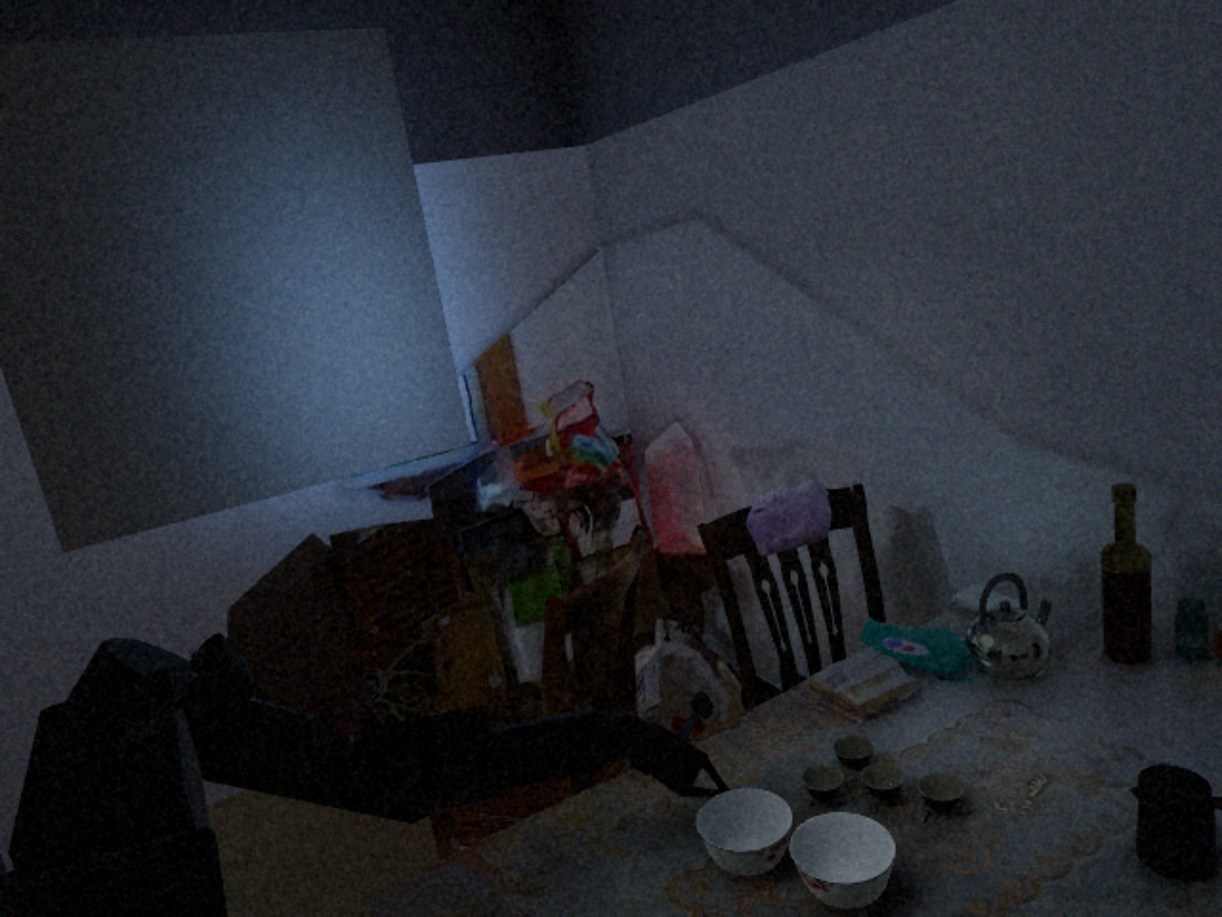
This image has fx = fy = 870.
Distance of the white bowl at <757, 845> relative to the teal packet at <949, 658>?

Best guess: 0.6 metres.

Verify: width of the white bowl at <757, 845> > 0.3 metres? True or false?

false

